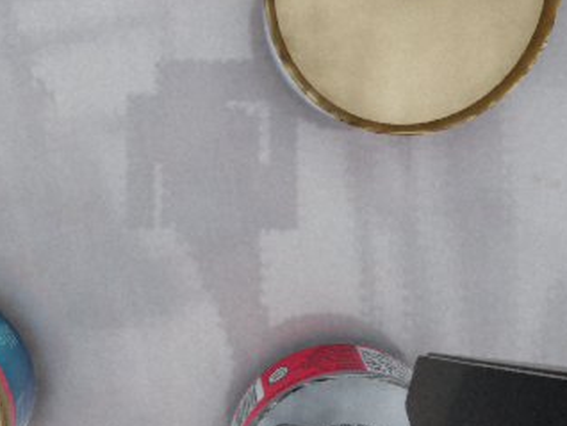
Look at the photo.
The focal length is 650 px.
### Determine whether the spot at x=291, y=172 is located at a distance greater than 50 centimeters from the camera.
No

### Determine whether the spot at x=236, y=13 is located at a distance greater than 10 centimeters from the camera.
Yes

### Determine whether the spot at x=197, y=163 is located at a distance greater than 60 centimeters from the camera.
No

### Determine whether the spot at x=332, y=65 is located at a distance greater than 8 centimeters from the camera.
Yes

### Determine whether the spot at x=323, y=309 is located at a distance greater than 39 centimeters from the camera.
No

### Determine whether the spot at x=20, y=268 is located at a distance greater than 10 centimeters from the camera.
Yes

